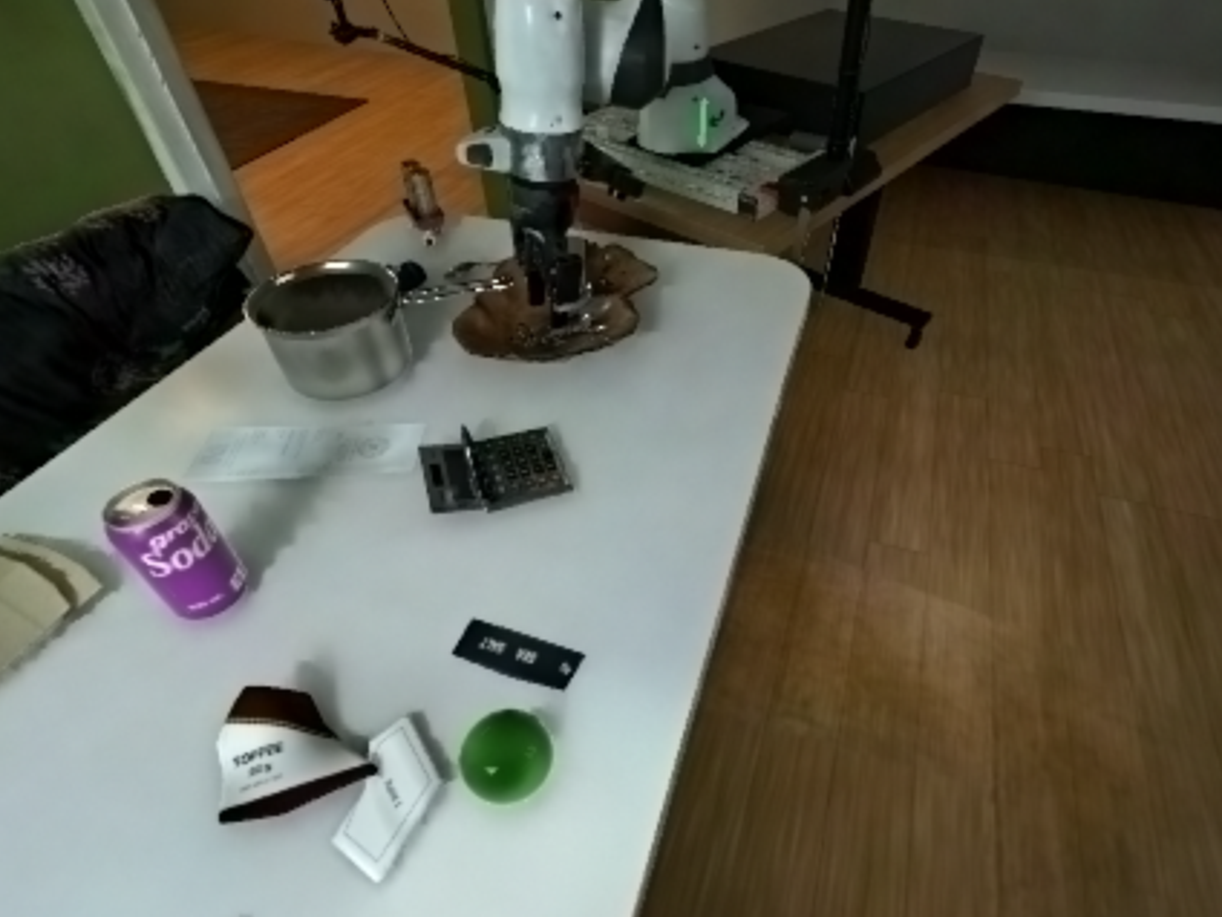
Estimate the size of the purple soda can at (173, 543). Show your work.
Real span: about 13.0 cm
Edge pixels: (123, 487), (230, 607)
Span in the image = sqrt((230 - 123)^2 + (607 - 487)^2) = 161 px
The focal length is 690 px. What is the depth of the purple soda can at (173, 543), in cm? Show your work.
Distance from the camera = focal length * real span / span in the image = 690 * 13.0 / 161 = 55.7 cm
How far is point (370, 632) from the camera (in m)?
0.601
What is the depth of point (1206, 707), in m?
1.327
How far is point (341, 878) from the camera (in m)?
0.463
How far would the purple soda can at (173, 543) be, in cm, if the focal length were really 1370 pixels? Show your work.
Distance from the camera = focal length * real span / span in the image = 1370 * 13.0 / 161 = 110.6 cm
